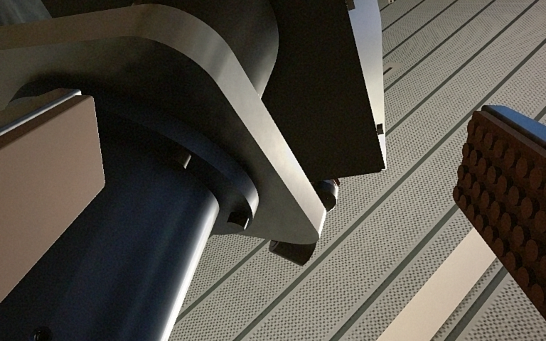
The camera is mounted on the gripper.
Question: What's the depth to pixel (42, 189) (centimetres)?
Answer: Its depth is about 6.9 cm.

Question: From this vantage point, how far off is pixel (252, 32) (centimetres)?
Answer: I'd say 23.2 cm.

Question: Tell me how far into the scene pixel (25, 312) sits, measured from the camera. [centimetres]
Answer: It's about 14.7 cm away.

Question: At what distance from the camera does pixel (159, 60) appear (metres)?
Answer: Depth: 0.141 m.

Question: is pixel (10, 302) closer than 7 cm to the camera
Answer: Nope.

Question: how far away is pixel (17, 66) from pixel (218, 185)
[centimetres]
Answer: My estimate is 9.4 cm.

